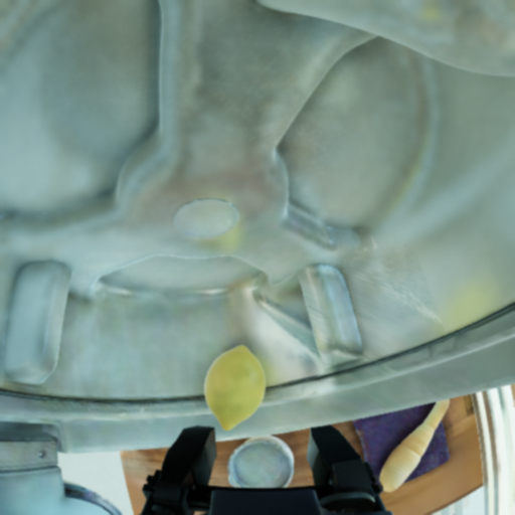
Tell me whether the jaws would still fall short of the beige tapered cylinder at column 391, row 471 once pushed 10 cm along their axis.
Nope
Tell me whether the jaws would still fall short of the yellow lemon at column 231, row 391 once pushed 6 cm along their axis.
Nope
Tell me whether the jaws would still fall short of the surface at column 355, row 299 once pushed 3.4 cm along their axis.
Yep
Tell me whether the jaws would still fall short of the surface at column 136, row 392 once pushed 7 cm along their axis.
Nope
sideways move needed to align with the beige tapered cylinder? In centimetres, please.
Right: 12.7 cm
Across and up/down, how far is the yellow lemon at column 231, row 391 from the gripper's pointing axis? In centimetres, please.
Left: 1.7 cm, up: 1.6 cm
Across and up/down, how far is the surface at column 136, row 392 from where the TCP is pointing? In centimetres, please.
Left: 8.7 cm, up: 0.1 cm
